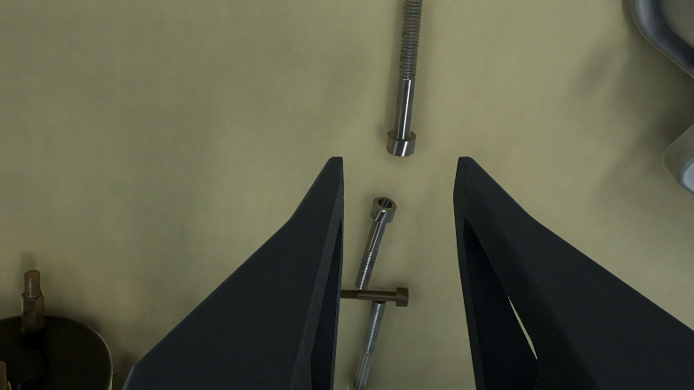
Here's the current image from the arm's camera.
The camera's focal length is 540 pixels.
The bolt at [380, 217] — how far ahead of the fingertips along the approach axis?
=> 1 inch
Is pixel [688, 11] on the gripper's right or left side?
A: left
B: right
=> B: right
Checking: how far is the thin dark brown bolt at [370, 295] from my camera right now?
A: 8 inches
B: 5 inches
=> A: 8 inches
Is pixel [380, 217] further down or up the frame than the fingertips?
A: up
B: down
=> B: down
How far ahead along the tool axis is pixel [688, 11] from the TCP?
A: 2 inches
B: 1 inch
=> B: 1 inch
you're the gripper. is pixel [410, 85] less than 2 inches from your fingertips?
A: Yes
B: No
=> A: Yes
